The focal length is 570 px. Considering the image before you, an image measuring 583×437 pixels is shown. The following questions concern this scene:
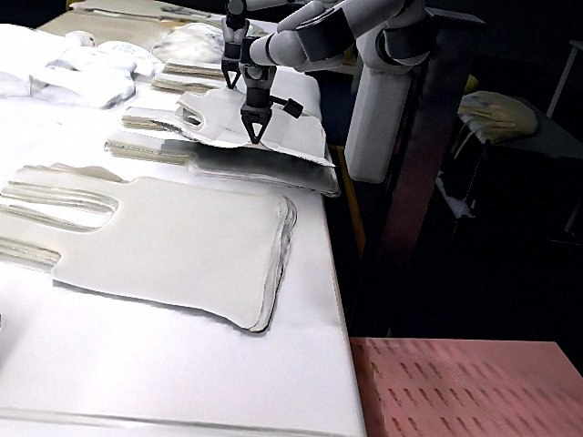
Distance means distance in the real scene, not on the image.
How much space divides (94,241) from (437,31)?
869 millimetres

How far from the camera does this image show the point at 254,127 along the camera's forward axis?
5.569ft

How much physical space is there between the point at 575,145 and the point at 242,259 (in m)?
2.325

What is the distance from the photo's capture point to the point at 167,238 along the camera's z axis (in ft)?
3.869

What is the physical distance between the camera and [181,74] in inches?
86.55

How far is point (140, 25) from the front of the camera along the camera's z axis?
8.989ft

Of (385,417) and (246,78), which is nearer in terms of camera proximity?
(385,417)

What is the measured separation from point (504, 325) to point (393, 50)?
63.00 inches

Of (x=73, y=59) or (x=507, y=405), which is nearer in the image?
(x=507, y=405)

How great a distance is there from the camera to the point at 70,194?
4.171ft

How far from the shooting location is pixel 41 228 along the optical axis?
3.723 feet

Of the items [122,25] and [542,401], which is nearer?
[542,401]

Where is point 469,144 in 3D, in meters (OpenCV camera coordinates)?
(1.001, -0.417, 3.180)

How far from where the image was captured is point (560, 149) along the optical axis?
9.008ft

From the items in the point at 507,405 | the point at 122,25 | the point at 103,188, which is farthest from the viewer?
the point at 122,25

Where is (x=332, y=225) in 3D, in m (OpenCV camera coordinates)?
(0.206, 0.035, 2.876)

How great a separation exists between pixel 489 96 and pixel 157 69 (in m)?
1.981

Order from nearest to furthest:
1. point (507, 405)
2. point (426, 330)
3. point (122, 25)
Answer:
1. point (507, 405)
2. point (426, 330)
3. point (122, 25)

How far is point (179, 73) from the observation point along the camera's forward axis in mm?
2197

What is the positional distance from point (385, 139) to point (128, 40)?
1.575m

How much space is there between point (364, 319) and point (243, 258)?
24.79 inches

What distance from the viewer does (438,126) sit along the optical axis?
1.370 m

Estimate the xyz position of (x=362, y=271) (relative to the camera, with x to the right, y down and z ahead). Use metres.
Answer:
(0.204, 0.154, 1.638)
